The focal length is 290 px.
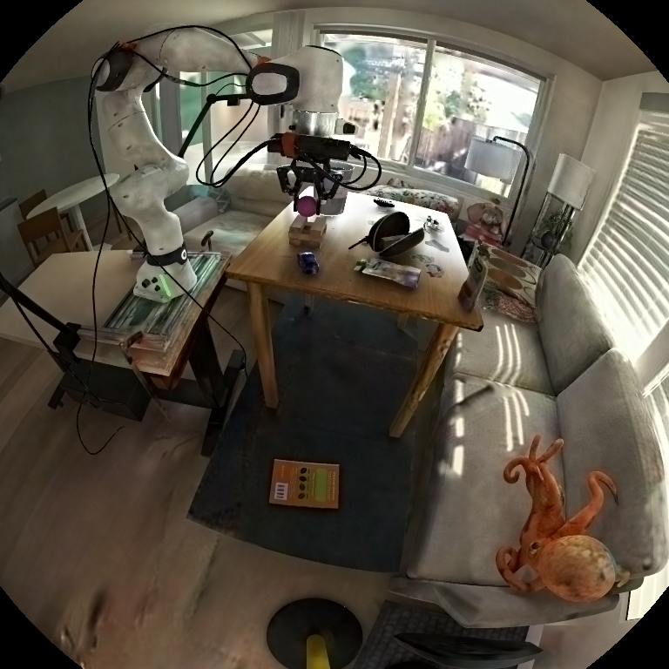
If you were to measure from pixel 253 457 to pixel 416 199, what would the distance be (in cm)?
177.1

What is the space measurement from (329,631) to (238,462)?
0.736 m

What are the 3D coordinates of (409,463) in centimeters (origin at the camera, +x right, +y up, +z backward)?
(23.6, -40.5, -82.1)

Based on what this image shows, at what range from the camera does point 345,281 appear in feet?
1.744

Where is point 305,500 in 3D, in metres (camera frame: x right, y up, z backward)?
(-0.081, -0.461, -0.708)

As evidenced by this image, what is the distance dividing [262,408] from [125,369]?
759mm

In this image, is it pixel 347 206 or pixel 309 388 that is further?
pixel 309 388

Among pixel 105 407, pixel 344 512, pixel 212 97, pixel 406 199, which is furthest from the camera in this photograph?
pixel 406 199

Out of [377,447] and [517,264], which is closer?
[377,447]

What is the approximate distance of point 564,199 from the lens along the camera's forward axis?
1388mm

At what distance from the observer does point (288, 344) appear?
1122 mm

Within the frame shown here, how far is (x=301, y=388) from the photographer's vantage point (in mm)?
984

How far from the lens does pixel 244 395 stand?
936mm

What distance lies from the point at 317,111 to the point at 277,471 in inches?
34.41

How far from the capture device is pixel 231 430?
2.755ft

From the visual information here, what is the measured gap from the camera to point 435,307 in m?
0.506

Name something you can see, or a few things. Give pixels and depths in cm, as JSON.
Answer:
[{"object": "shelf lamp", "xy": [571, 189], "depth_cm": 131.4}, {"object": "book", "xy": [308, 480], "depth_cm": 75.2}]

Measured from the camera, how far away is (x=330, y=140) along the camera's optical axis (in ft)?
1.315
